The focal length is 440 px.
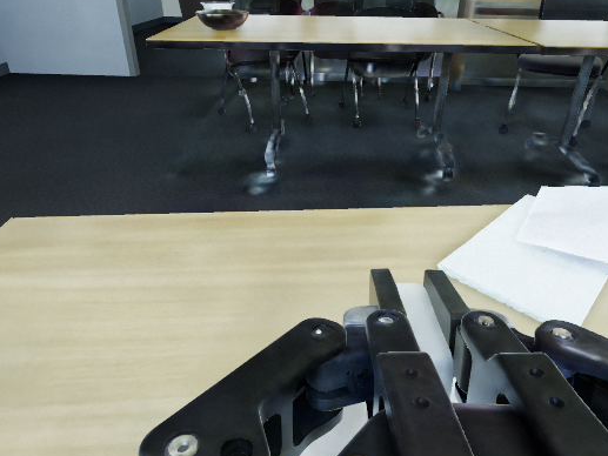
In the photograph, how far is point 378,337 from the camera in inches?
4.48

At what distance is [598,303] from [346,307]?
0.21 metres

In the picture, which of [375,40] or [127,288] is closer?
[127,288]

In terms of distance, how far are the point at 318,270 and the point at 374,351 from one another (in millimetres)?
286

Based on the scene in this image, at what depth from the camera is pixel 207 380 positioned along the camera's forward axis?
0.29 m

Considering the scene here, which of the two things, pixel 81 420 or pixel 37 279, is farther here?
pixel 37 279

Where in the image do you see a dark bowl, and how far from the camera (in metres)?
[219, 19], 1.589 metres

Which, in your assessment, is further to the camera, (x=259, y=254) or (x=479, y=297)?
(x=259, y=254)

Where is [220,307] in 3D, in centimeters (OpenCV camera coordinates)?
(-6.6, 6.3, 35.5)

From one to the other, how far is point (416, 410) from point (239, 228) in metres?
0.39

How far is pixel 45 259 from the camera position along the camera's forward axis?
0.41m

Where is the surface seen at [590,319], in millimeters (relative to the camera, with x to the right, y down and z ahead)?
(226, 72, 339)

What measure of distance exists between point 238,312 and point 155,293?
0.07 meters

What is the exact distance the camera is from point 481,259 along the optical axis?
39.2 cm

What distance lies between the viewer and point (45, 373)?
302mm

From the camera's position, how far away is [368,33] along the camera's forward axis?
1.62m

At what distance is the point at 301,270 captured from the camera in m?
0.39

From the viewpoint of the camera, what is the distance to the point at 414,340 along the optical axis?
113mm
